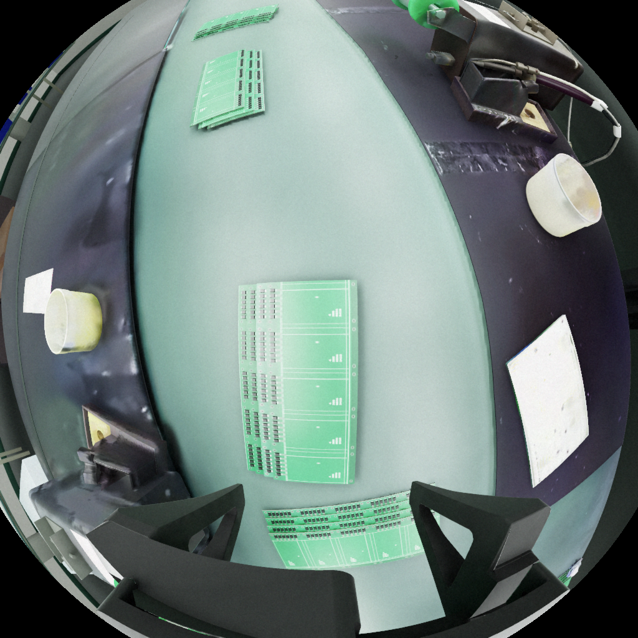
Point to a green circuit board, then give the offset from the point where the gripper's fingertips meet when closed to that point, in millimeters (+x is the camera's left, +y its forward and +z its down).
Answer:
[242, 293], offset (78, 126, -117)

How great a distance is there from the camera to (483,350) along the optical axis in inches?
8.47

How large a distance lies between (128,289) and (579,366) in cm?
55.5

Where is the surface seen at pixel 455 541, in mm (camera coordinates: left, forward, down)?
(-176, 206, 288)

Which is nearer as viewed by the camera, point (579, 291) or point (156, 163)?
point (579, 291)

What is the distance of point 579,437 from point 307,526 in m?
0.364

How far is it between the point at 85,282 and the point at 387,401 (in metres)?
0.428

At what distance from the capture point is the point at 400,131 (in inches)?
9.03

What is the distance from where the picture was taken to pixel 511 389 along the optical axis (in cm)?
20.3

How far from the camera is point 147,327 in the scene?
0.829 ft

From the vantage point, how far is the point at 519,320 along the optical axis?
0.671 ft

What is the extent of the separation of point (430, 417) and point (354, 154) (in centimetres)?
28.2

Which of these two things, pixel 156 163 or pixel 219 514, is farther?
pixel 156 163

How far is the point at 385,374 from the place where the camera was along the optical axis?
0.225 meters

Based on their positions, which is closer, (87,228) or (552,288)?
(552,288)

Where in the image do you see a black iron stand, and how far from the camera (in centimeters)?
(495, 106), 18.4 centimeters

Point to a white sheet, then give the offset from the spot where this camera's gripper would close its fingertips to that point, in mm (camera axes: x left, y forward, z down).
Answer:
(547,432), offset (-262, 80, 39)

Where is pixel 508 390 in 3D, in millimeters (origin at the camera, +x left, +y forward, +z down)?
(-193, 204, 73)

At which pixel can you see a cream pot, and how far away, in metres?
(564, 200), 0.148 metres

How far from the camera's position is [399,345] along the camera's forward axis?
224 mm

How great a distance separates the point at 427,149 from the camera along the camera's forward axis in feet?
0.718

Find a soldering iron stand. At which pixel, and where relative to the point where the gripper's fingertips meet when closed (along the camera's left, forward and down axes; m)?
(133, 462), offset (0.205, 0.083, 0.062)
